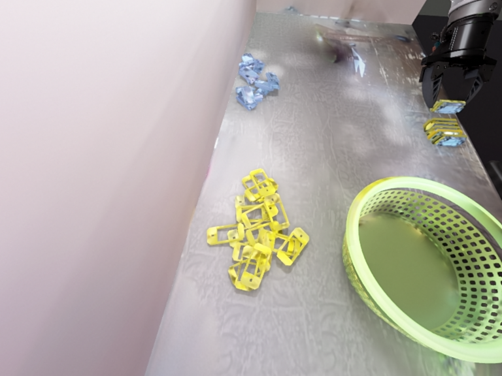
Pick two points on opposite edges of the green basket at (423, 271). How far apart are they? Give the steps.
True size ≈ 22.8 cm
Opposite edges: (422, 178), (422, 344)
Apparent size = 344 - 178 = 166 px
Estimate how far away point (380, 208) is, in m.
0.363
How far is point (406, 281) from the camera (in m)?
0.314
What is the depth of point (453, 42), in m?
0.416
